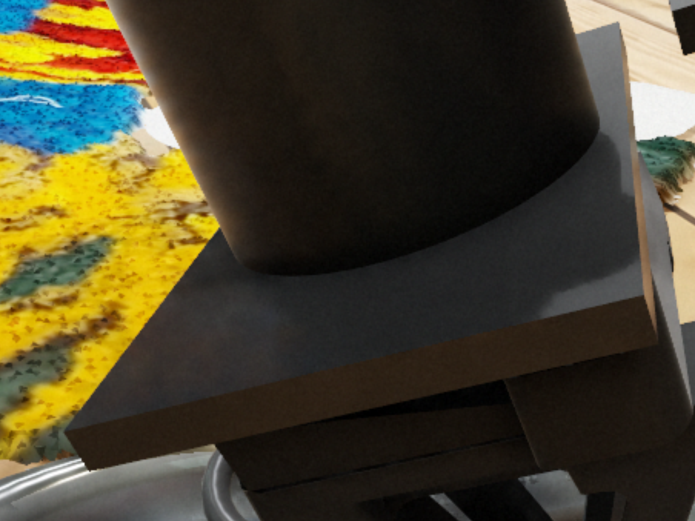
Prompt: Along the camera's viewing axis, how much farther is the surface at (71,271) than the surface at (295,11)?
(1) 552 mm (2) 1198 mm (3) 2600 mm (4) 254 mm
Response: 4

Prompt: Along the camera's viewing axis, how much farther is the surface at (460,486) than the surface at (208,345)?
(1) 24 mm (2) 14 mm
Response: 1

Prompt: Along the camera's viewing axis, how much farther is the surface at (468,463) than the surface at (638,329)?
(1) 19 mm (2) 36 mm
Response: 2

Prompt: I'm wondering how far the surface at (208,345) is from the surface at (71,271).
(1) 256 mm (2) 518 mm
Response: 1

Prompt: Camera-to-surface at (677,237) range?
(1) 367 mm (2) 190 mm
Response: 1

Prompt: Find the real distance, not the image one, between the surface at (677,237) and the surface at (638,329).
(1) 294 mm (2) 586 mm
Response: 1

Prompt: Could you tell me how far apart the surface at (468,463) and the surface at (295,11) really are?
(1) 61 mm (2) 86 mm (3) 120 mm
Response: 1

